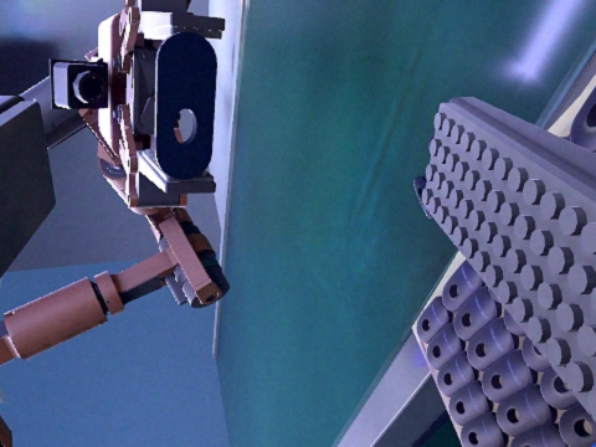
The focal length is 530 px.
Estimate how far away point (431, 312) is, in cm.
42.0
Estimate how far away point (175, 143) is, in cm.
20.9
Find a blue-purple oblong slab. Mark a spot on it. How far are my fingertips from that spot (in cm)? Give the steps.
Where the fingertips would meet: at (237, 137), depth ≈ 10.8 cm
Blue-purple oblong slab: at (484, 309), depth ≈ 35.4 cm
Ahead = object depth − fingertip depth = 35.4 − 10.8 = 24.6 cm
Right of the fingertips ≈ 16.3 cm
Down from the fingertips ≈ 7.5 cm
Total distance = √(ahead² + right² + down²) = √(24.6² + 16.3² + 7.5²) = 30.4 cm
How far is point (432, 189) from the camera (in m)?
0.098
